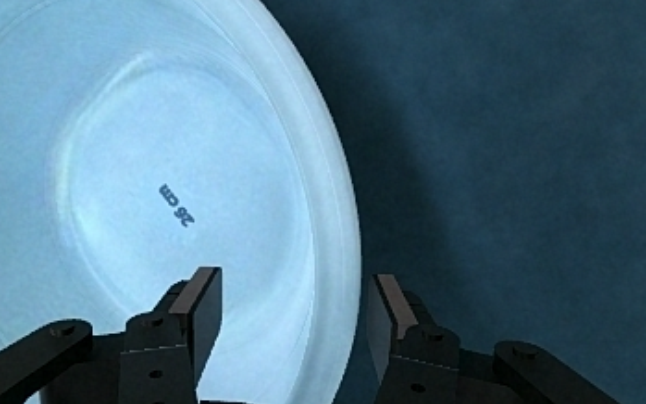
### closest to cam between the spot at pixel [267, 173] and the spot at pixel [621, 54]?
The spot at pixel [621, 54].

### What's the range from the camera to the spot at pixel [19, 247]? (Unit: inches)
10.8 inches.

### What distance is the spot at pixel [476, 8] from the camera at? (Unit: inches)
8.4 inches.

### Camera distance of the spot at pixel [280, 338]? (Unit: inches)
9.0 inches.

